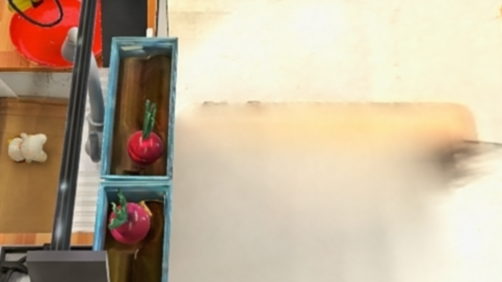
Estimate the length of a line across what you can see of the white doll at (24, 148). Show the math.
Actual size ≈ 5.7 cm
Edge pixels: (8, 148), (42, 148)
Size in the image = 42 - 8 = 34 px
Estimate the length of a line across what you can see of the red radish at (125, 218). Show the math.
Actual size ≈ 5.1 cm
Edge pixels: (112, 234), (137, 204)
Size in the image = sqrt((137 - 112)^2 + (234 - 204)^2) = 39 px
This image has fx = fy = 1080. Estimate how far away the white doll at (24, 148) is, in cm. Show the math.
Depth = focal length * actual size / size in the image = 1080 * 5.7 / 34 = 181.1 cm
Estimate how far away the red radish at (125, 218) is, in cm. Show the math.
Depth = focal length * actual size / size in the image = 1080 * 5.1 / 39 = 141.2 cm
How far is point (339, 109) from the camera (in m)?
2.534
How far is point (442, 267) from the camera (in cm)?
226.1
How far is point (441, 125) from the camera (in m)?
2.522
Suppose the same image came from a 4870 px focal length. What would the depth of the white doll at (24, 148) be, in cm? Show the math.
Depth = focal length * actual size / size in the image = 4870 * 5.7 / 34 = 816.4 cm
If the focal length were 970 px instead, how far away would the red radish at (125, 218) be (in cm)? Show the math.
Depth = focal length * actual size / size in the image = 970 * 5.1 / 39 = 126.8 cm
